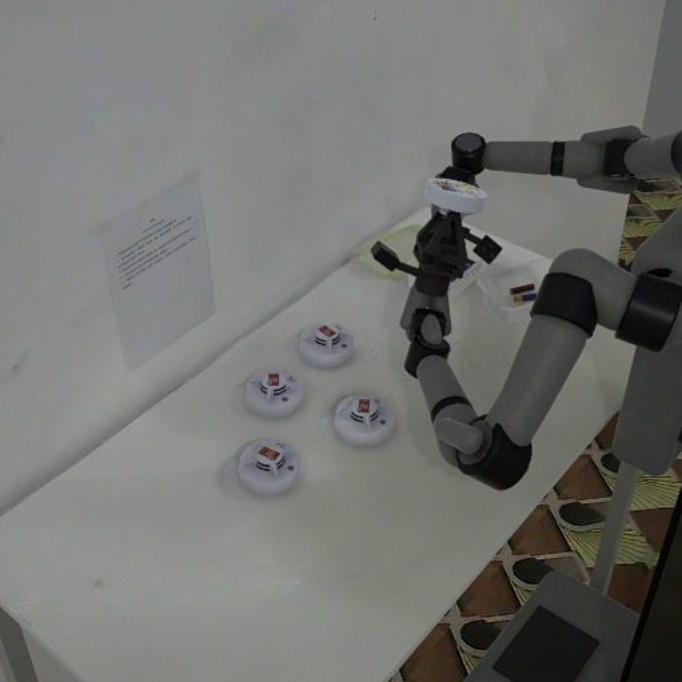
Q1. Which one is closer up, the spot at (661,561) or the spot at (566,606)?
A1. The spot at (661,561).

Q2. At what distance from the camera does the spot at (677,562) appear?
A2. About 171 centimeters.

Q3. Say which is more distant from the camera: the spot at (627,308) or the white smoke detector at (362,422).
A3. The white smoke detector at (362,422).

Q4. Measure the straight-line distance from the white smoke detector at (362,422) to the spot at (627,308).
A4. About 50 centimeters.

Q5. I want the depth gap: how far behind the spot at (268,373) is the spot at (533,630)?
A5. About 51 centimeters.

